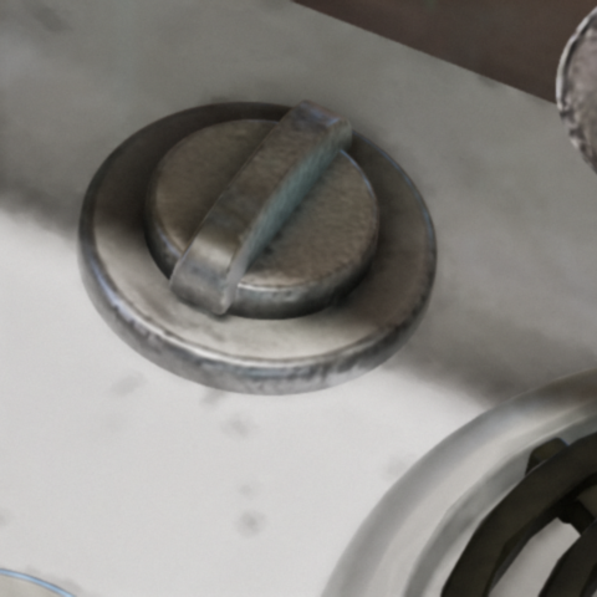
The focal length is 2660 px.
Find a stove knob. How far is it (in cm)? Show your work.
Pixel: (260, 238)
Endpoints: (149, 250), (372, 189)
Size in the image = sqrt((372 - 149)^2 + (250 - 189)^2) = 231 px
Real size ≈ 3.5 cm
Distance = focal length * real size / size in the image = 2660 * 3.5 / 231 = 40.3 cm
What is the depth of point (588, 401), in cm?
37.9
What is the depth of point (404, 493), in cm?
36.5
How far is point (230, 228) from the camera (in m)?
0.380
